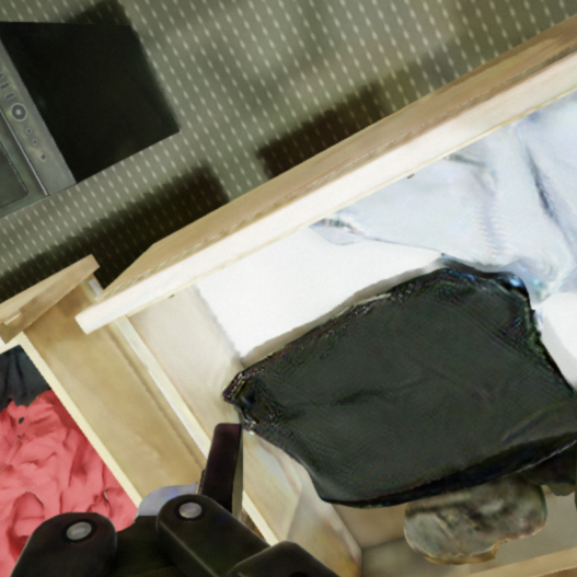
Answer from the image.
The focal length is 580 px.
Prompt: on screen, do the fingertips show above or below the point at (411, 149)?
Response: below

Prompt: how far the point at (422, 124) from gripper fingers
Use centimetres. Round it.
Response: 35 cm

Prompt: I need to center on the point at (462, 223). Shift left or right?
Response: right

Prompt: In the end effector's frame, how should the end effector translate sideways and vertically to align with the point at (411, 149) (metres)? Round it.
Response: right by 0.06 m, then up by 0.09 m

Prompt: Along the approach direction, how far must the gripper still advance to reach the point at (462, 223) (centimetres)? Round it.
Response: 40 cm

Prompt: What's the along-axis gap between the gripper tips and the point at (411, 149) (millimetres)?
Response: 279 mm

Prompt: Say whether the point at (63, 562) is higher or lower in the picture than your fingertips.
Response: lower

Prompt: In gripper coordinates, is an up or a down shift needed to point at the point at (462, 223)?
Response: up

